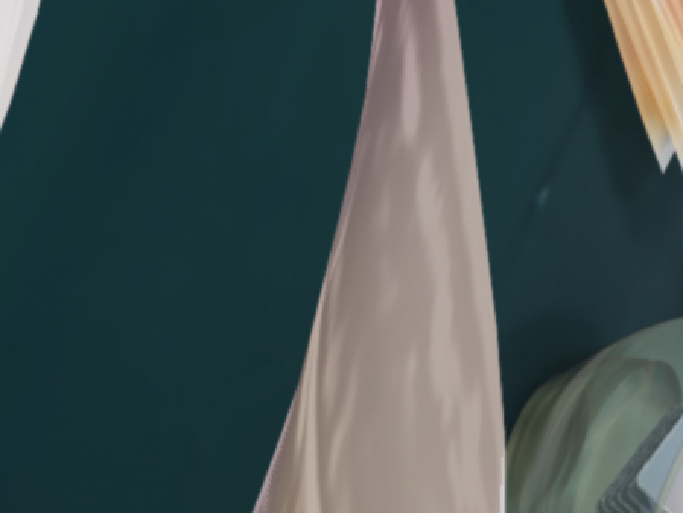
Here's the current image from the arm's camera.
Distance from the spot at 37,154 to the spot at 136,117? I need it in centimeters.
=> 2.4 cm
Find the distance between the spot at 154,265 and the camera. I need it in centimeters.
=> 31.2 cm
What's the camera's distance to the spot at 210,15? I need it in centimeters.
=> 30.5 cm
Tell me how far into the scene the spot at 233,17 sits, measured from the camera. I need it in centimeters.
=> 31.0 cm
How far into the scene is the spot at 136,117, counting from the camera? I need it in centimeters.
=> 29.6 cm
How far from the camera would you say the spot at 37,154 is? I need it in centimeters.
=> 27.9 cm
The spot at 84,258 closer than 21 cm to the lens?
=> nope
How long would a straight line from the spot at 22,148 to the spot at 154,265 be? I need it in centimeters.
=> 4.6 cm
